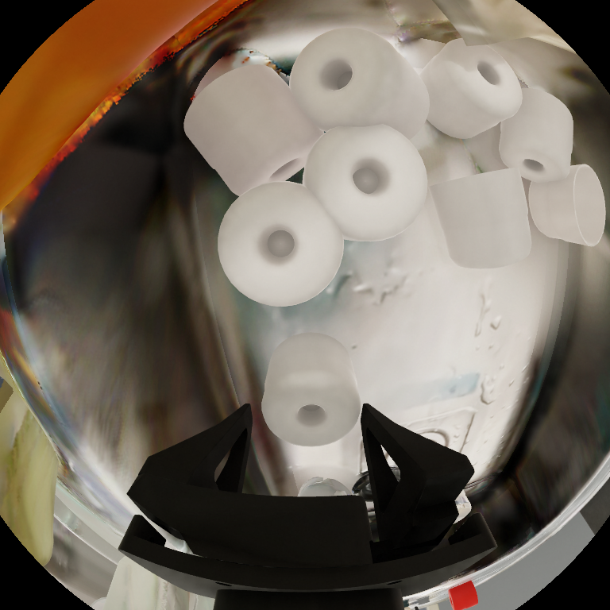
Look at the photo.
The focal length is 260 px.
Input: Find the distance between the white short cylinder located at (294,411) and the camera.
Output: roughly 131 millimetres
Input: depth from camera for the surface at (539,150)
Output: roughly 89 millimetres
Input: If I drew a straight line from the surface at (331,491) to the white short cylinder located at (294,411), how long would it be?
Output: roughly 176 millimetres
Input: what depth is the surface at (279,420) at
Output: roughly 133 millimetres
